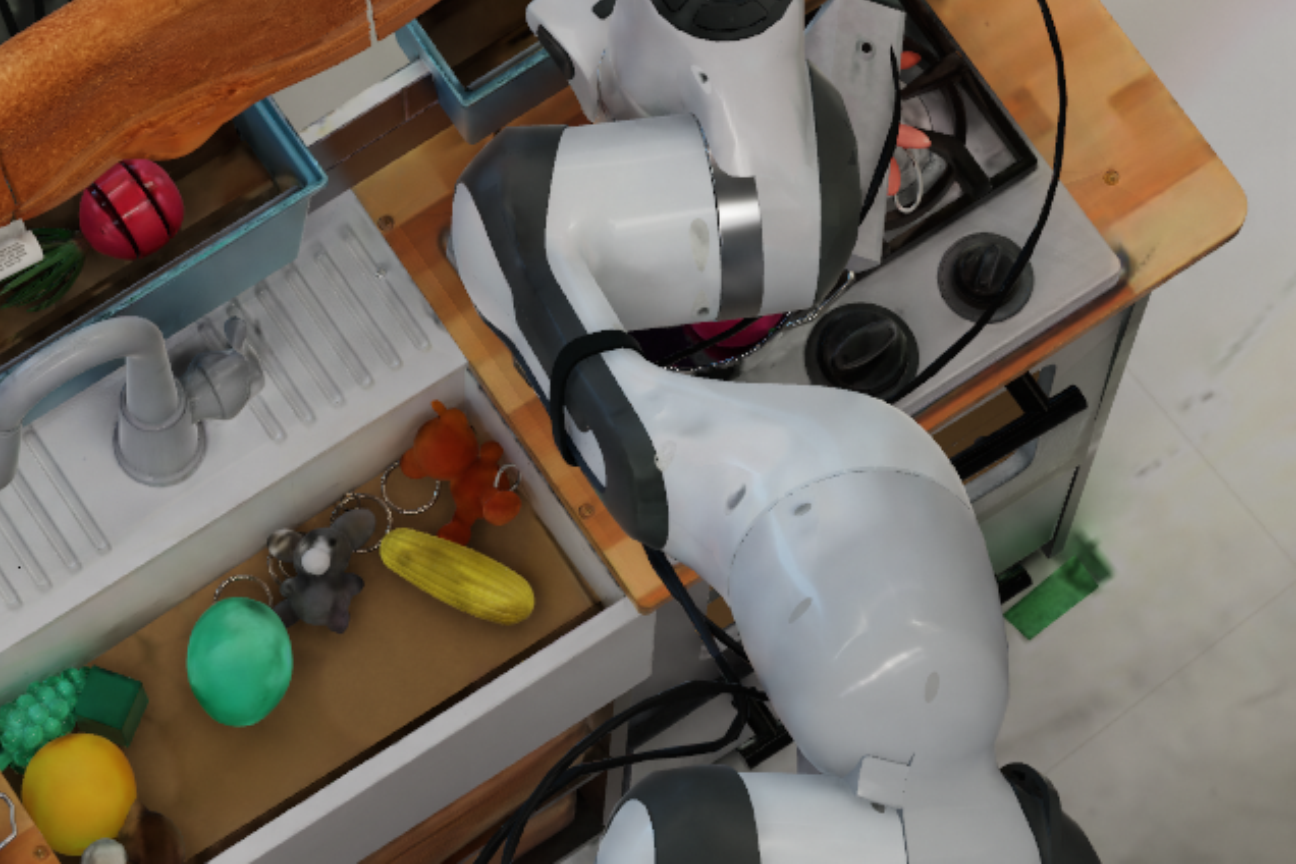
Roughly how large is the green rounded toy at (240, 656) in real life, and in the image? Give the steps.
Actual span ≈ 6.7 cm
Edges: (240, 597), (240, 724)
Span in the image = 724 - 597 = 127 px
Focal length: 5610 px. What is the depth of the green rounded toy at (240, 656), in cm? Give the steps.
Depth = focal length × actual span / span in the image = 5610 × 6.7 / 127 = 296.0 cm
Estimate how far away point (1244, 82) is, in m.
3.629
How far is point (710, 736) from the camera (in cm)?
336.6
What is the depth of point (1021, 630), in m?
3.503
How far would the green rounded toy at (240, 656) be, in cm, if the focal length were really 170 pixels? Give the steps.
Depth = focal length × actual span / span in the image = 170 × 6.7 / 127 = 9.0 cm
